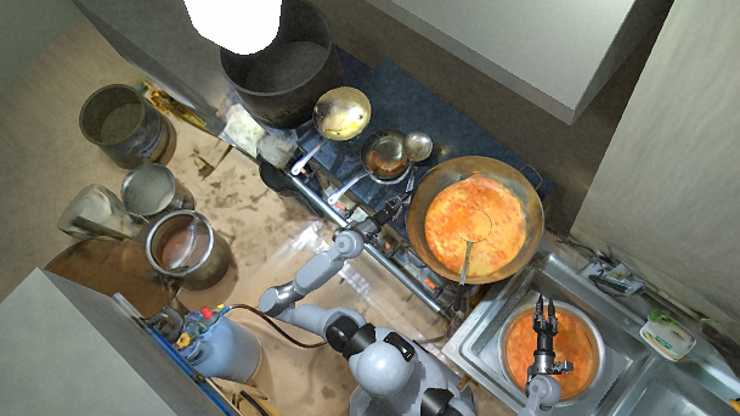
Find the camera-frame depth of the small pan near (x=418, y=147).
Maybe 2.31 metres.
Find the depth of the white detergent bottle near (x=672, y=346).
Maybe 2.05 metres.
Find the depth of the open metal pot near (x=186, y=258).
Maybe 3.27 metres.
